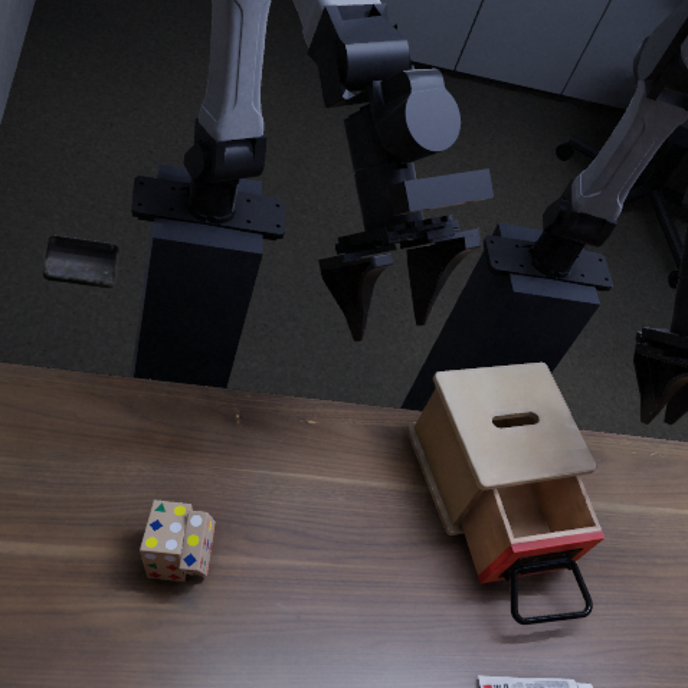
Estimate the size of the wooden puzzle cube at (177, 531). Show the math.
True size ≈ 7.6 cm
Opposite edges: (170, 579), (182, 502)
Size in the image = √((182 - 170)² + (579 - 502)²) = 78 px
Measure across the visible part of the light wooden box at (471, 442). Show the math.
True size ≈ 18.3 cm
Opposite edges: (420, 467), (564, 399)
Size in the image = √((564 - 420)² + (467 - 399)²) = 159 px
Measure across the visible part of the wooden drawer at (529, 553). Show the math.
True size ≈ 13.7 cm
Opposite edges: (473, 563), (598, 543)
Size in the image = √((598 - 473)² + (563 - 543)²) = 127 px
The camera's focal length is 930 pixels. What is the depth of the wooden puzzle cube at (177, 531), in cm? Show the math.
Depth = focal length × true size / size in the image = 930 × 7.6 / 78 = 90.6 cm
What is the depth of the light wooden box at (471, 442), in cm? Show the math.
Depth = focal length × true size / size in the image = 930 × 18.3 / 159 = 107.0 cm
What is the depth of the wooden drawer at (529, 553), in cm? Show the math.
Depth = focal length × true size / size in the image = 930 × 13.7 / 127 = 100.3 cm
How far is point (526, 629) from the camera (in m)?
1.01
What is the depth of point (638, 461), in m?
1.20
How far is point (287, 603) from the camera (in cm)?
94.2
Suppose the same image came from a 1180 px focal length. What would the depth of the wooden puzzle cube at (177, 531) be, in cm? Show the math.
Depth = focal length × true size / size in the image = 1180 × 7.6 / 78 = 115.0 cm
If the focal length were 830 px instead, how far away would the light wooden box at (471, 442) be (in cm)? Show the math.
Depth = focal length × true size / size in the image = 830 × 18.3 / 159 = 95.5 cm
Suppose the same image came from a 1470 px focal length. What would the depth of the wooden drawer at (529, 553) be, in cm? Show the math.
Depth = focal length × true size / size in the image = 1470 × 13.7 / 127 = 158.6 cm
